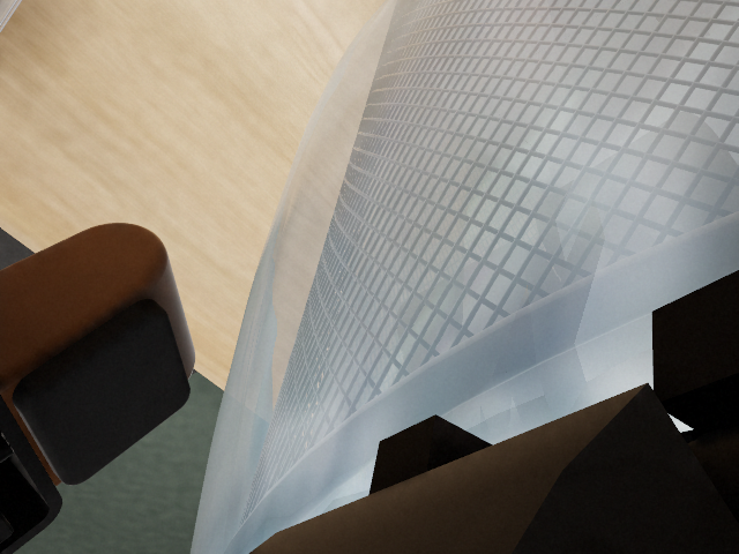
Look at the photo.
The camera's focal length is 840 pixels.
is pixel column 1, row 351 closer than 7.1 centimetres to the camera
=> no
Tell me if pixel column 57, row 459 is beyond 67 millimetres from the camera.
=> yes
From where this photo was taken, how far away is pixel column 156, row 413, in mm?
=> 118 millimetres
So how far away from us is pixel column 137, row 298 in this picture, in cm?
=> 10.8 centimetres
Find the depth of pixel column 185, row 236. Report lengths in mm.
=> 417 millimetres
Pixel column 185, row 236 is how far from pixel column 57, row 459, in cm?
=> 31.7 centimetres
